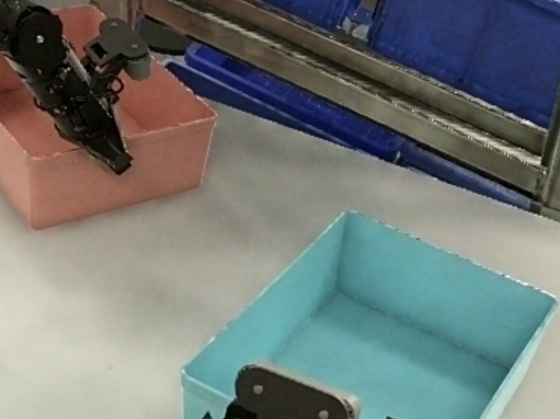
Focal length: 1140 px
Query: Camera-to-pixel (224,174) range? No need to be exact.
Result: 1.4 m
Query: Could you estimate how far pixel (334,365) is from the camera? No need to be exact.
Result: 1.1 m
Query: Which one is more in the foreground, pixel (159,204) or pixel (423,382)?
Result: pixel (423,382)
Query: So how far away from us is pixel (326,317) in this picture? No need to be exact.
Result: 1.2 m
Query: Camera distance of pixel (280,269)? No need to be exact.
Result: 1.3 m
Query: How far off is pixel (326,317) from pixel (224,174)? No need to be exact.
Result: 0.3 m
